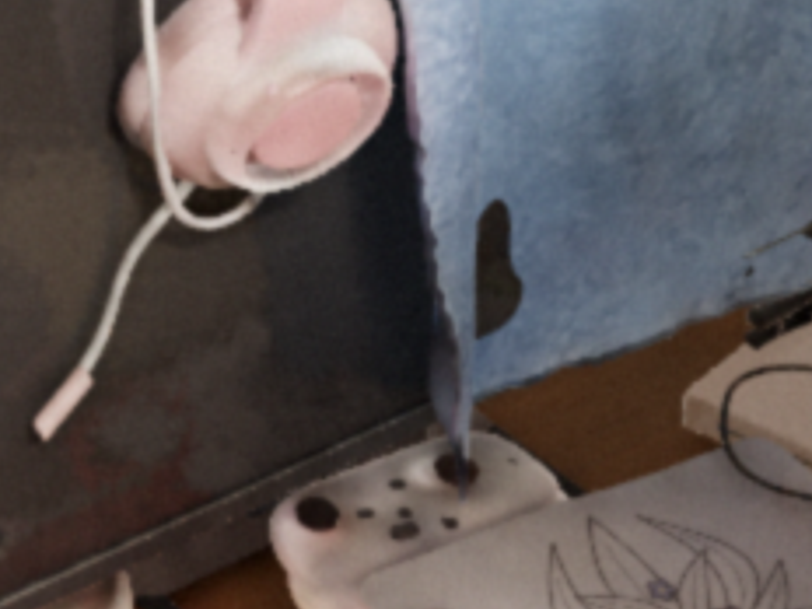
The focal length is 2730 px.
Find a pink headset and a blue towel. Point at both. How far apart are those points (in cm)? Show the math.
Pink headset: at (225, 103), depth ≈ 90.5 cm
Blue towel: at (624, 215), depth ≈ 111.6 cm
Difference in the image plane ≈ 15.9 cm
Depth difference = 111.6 - 90.5 = 21.1 cm
Straight-line distance = sqrt(difference in the image plane^2 + depth difference^2) = sqrt(15.9^2 + 21.1^2) = 26.4 cm
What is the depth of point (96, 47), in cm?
92.7
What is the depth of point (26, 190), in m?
0.936
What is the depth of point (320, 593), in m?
1.110
